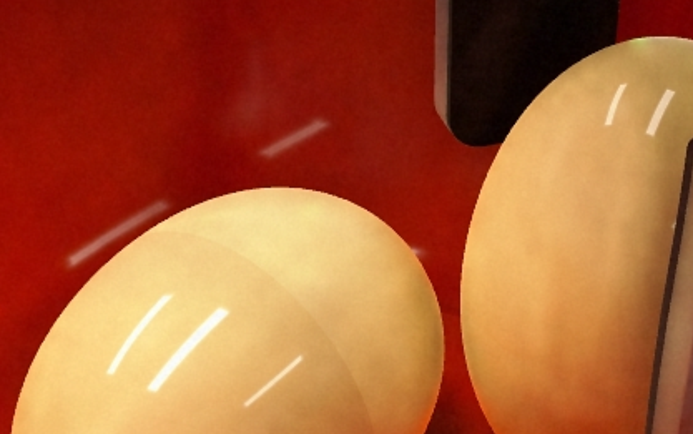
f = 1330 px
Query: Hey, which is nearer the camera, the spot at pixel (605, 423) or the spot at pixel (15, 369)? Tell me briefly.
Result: The spot at pixel (605, 423) is closer to the camera.
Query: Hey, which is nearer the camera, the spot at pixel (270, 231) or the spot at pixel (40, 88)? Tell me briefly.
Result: The spot at pixel (270, 231) is closer to the camera.
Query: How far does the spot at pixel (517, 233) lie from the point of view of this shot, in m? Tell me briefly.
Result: About 0.150 m.
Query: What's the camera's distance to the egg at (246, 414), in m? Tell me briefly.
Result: The depth is 0.144 m.
